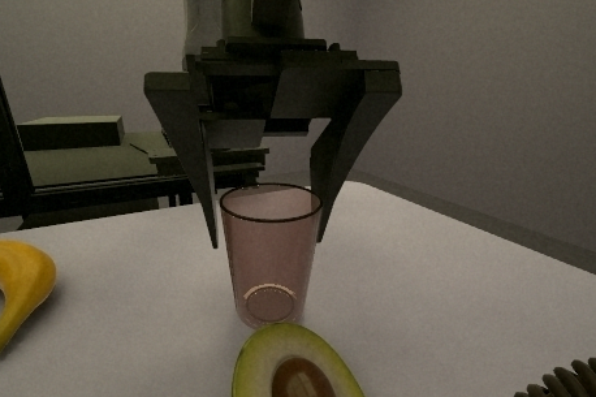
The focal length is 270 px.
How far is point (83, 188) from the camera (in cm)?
47.1
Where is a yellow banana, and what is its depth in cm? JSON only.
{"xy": [26, 273], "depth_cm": 20.7}
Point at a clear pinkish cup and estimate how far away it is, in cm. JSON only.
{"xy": [276, 283], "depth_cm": 17.2}
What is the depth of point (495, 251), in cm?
29.6
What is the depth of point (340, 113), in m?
0.163
